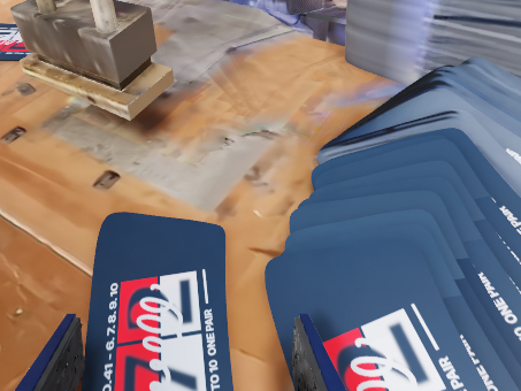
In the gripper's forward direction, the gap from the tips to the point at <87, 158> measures 0.174m.
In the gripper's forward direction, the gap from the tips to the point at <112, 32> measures 0.120m.
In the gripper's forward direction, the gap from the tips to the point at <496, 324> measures 0.017m.
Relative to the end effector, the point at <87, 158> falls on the left.
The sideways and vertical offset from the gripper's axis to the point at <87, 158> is 0.087m left and 0.044m up.
